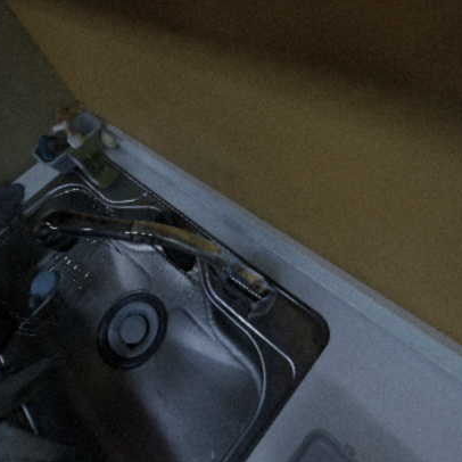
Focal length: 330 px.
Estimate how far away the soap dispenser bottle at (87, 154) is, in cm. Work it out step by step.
True span: about 19.9 cm
Edges: (59, 123), (112, 182)
Span in the image = sqrt((112 - 59)^2 + (182 - 123)^2) = 79 px
Distance = focal length * true span / span in the image = 330 * 19.9 / 79 = 83.1 cm
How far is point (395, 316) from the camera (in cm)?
49.2
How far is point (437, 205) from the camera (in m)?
0.297
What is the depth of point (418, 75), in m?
0.225
